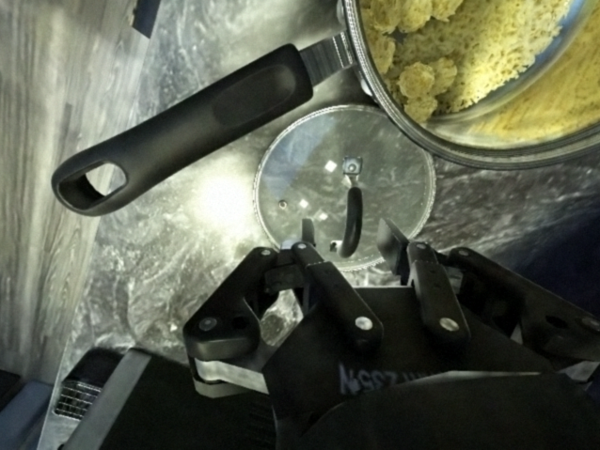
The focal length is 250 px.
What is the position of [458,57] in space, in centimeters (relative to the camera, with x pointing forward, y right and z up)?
(17.3, 11.2, 11.8)

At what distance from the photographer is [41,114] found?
1027mm

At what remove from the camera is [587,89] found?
0.14 metres

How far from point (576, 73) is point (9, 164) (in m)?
1.82

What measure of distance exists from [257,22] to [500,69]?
17.7 centimetres

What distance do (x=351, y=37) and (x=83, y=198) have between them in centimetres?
14.1

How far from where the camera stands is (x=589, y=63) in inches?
5.67

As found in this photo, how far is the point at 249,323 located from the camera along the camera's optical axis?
3.21 inches

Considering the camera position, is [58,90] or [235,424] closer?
[235,424]

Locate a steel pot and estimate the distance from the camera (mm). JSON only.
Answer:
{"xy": [550, 107], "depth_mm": 147}

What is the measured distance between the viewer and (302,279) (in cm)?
12.7

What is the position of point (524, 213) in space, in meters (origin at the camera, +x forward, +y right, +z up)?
(0.243, 0.222, 0.011)

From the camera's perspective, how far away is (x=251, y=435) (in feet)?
1.21

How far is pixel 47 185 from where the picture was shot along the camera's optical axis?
3.901 ft

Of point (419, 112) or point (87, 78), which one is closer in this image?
point (419, 112)

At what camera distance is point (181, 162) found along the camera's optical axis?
4.13 inches

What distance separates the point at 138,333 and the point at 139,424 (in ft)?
0.36
